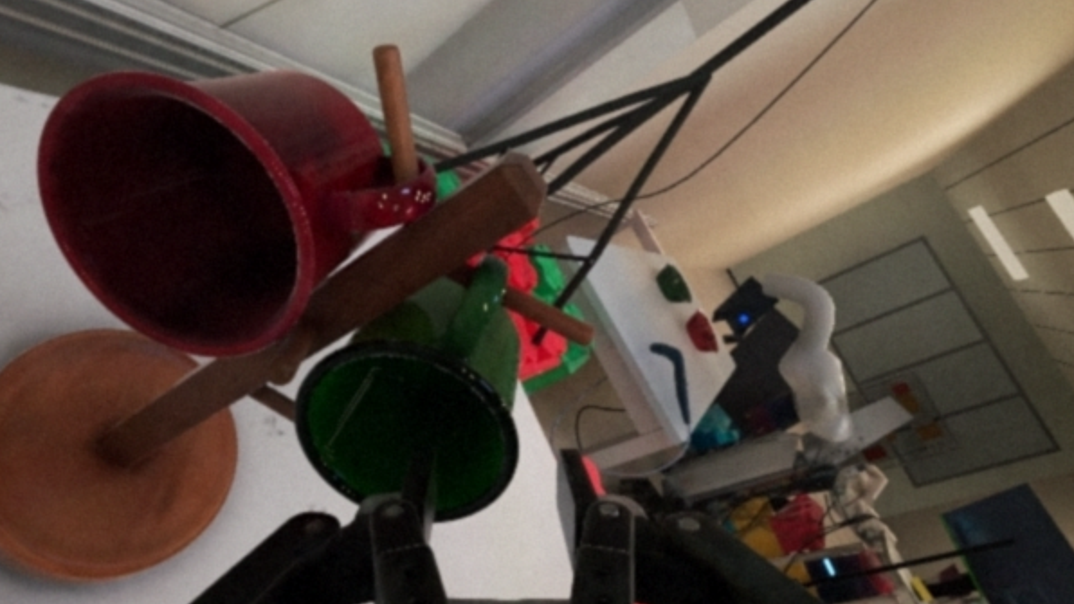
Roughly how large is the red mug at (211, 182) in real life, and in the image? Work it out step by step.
Physical span ≈ 12.0 cm
Opposite edges: (88, 289), (328, 82)
Span in pixels = √((328 - 88)² + (289 - 82)²) = 317 px
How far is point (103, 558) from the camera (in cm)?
29.3
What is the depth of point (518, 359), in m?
0.258
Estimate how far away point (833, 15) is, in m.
1.476
